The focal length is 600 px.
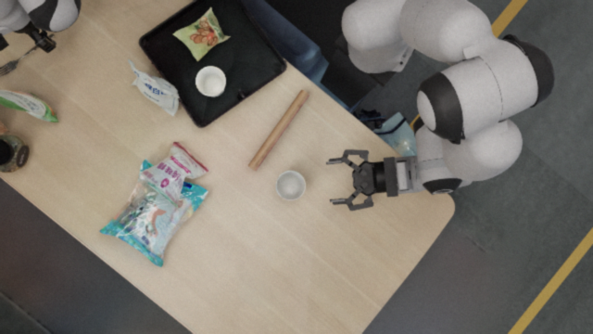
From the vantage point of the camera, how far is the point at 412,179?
1387 millimetres

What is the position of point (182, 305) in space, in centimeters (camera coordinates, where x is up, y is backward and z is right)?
(-35.5, -153.4, -29.1)

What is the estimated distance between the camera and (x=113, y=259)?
152.8 centimetres

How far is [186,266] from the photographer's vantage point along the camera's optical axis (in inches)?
60.46

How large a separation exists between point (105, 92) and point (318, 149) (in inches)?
22.31

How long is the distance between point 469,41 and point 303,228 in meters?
0.750

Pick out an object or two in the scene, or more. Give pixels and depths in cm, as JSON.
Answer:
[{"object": "white corn starch bag", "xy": [6, 96], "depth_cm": 139.9}, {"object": "metal fork", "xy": [11, 67], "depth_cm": 152.3}, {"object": "cup", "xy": [291, 189], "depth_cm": 153.2}, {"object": "small green snack bag", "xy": [195, 38], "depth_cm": 151.4}]

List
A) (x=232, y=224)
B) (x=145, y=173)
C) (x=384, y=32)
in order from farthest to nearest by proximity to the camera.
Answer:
(x=232, y=224) → (x=145, y=173) → (x=384, y=32)

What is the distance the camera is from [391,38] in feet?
3.886

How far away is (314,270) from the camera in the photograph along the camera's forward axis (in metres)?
1.549

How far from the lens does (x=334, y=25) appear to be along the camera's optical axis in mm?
2227

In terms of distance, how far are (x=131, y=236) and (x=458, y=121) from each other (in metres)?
0.894

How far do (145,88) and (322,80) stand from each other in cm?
72.0

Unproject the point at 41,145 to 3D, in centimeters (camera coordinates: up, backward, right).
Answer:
(5.5, -152.6, -65.0)

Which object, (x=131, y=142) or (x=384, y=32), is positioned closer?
(x=384, y=32)

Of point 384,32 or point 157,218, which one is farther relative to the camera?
point 157,218

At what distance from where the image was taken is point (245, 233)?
5.063ft

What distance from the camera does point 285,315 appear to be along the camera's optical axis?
1.544 metres
